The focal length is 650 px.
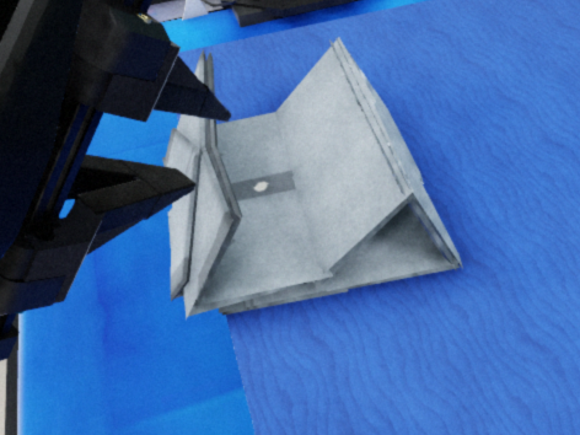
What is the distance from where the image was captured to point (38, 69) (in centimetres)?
15.1

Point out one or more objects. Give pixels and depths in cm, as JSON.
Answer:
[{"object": "shirt", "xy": [243, 235], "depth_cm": 38.7}]

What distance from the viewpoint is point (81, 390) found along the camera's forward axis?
0.431 meters

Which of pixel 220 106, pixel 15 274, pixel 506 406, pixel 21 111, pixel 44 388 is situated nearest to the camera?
pixel 21 111

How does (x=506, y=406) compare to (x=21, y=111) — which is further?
(x=506, y=406)

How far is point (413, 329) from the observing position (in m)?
0.349

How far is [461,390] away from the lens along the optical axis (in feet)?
1.043

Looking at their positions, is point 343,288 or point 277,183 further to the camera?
point 277,183

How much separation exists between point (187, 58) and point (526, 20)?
31.4cm

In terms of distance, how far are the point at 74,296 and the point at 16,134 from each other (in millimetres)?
365

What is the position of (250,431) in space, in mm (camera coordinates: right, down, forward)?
(-24, 130, 393)

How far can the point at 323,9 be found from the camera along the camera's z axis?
0.779 m

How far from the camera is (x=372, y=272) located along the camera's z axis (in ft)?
1.218

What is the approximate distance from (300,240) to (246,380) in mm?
87

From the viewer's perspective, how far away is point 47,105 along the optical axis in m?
0.156

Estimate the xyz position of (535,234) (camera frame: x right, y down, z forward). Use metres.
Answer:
(0.151, 0.010, 0.391)

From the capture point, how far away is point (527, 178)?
42.9 cm

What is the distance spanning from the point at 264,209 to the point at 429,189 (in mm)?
114
